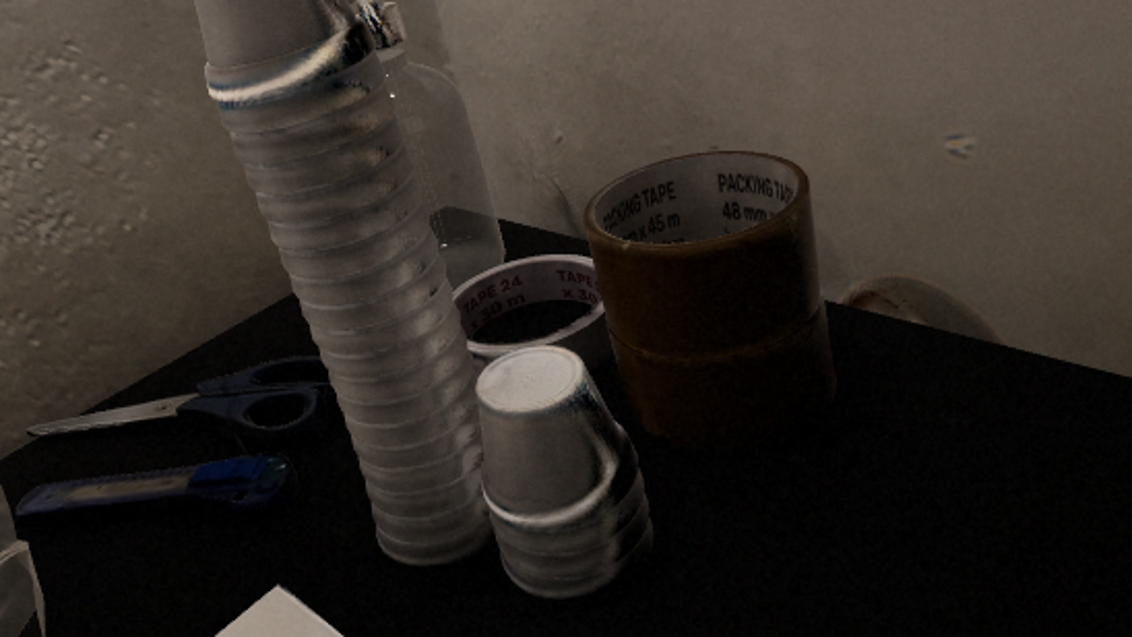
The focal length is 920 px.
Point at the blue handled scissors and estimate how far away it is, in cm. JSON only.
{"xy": [306, 391], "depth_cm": 45.7}
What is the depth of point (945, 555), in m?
0.294
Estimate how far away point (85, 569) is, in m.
0.404
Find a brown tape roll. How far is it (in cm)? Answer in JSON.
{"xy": [732, 216], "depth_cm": 39.2}
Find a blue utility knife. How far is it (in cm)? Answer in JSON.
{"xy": [197, 489], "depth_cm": 41.5}
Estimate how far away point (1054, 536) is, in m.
0.289
